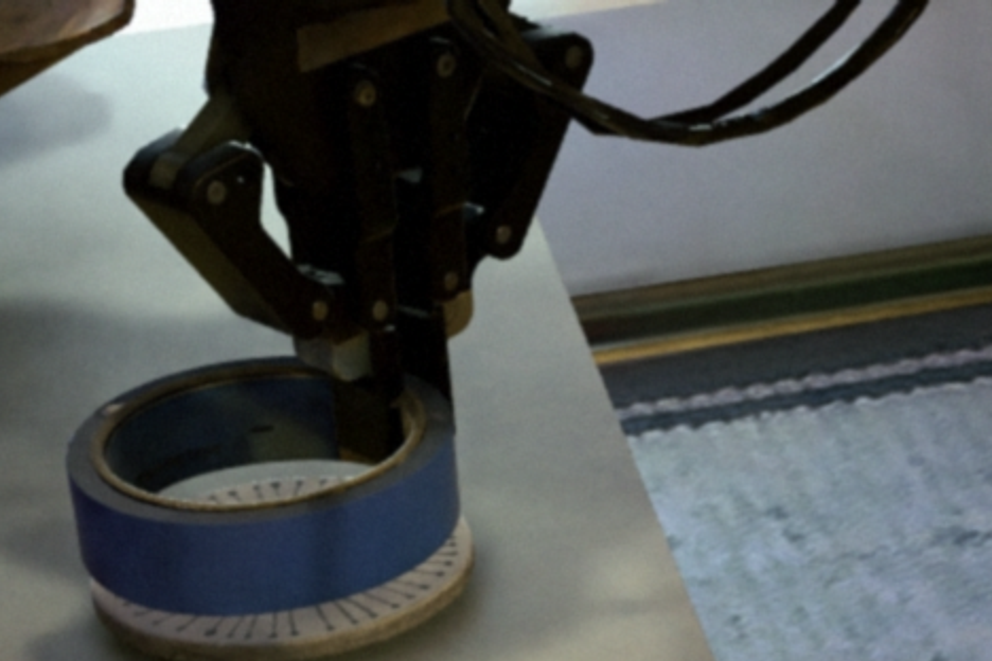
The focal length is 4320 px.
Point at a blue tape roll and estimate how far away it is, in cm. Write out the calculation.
Pixel: (128, 547)
Edge pixels: (74, 509), (455, 461)
Apparent size = √((455 - 74)² + (509 - 461)²) = 384 px
Real size ≈ 9.2 cm
Depth = focal length · real size / apparent size = 4320 · 9.2 / 384 = 103.5 cm
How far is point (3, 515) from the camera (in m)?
1.229
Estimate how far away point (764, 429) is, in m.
3.044
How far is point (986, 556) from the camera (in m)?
2.830
